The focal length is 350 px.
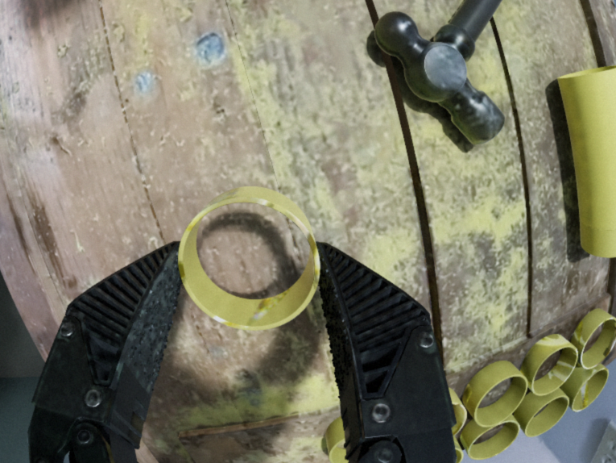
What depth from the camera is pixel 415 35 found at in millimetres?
157

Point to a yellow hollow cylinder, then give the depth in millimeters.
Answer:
(593, 241), 195 millimeters

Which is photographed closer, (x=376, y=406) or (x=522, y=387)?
(x=376, y=406)

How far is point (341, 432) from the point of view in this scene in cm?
22.3

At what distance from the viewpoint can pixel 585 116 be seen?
0.545 feet

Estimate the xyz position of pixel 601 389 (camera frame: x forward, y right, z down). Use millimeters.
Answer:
(244, 296, 164)

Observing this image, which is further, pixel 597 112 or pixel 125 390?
pixel 597 112

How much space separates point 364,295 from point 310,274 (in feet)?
0.098

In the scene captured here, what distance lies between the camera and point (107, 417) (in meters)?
0.070

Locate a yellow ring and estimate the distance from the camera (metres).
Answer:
(299,291), 0.137 metres

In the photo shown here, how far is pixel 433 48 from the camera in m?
0.156

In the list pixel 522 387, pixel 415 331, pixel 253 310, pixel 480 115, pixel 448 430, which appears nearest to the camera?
pixel 448 430

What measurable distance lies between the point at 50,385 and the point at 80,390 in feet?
0.033

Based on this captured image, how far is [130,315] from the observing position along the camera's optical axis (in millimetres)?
94

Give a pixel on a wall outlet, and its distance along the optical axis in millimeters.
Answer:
(609,429), 338 millimeters

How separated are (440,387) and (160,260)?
96mm

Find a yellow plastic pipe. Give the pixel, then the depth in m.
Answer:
[608, 151], 0.162 m

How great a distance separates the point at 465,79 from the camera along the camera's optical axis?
16.2 centimetres

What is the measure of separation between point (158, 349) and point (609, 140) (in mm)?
265

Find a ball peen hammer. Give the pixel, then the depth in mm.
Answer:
(443, 73), 160 mm

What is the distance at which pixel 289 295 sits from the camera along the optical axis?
14.3 centimetres

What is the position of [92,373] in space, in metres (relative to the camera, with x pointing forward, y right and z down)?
(0.076, -0.057, 0.039)
